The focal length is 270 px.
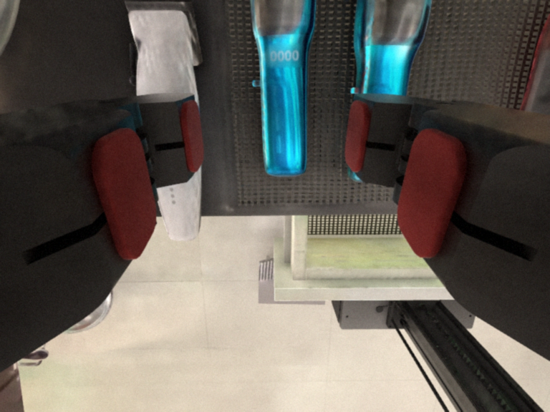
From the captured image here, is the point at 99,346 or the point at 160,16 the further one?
the point at 99,346

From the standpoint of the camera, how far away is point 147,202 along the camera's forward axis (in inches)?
3.35

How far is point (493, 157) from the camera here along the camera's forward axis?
54 millimetres

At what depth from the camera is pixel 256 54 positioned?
0.22 m

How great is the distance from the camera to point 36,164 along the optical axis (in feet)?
0.16

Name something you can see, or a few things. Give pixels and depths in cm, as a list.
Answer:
- blue clipper (285, 101): 19.5 cm

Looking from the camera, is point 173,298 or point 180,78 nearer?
point 180,78

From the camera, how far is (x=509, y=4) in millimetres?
208

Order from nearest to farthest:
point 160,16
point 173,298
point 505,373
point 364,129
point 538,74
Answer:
1. point 364,129
2. point 160,16
3. point 538,74
4. point 505,373
5. point 173,298

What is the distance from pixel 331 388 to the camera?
1672 mm

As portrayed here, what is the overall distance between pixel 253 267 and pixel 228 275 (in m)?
0.14

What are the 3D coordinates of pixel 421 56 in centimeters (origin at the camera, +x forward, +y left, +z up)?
(21.8, -11.8, 12.1)

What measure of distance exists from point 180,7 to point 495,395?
3.042 ft

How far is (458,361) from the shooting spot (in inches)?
29.45

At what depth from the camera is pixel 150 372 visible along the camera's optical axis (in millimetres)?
1619

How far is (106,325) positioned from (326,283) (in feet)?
5.45

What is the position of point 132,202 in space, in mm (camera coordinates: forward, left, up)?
(74, 39, 1)
